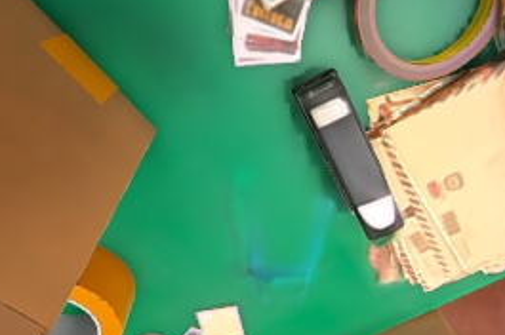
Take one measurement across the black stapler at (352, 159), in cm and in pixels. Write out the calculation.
Actual size ≈ 12.9 cm
Edge pixels: (312, 78), (393, 241)
Size in pixels = √((393 - 312)² + (241 - 78)²) = 182 px
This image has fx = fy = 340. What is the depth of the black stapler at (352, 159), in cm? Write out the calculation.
Distance from the camera = focal length · actual size / size in pixels = 340 · 12.9 / 182 = 24.1 cm
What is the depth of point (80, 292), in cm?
24.4
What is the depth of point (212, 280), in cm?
31.1
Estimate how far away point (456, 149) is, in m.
0.251
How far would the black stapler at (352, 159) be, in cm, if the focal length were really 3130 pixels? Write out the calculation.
Distance from the camera = focal length · actual size / size in pixels = 3130 · 12.9 / 182 = 221.9 cm
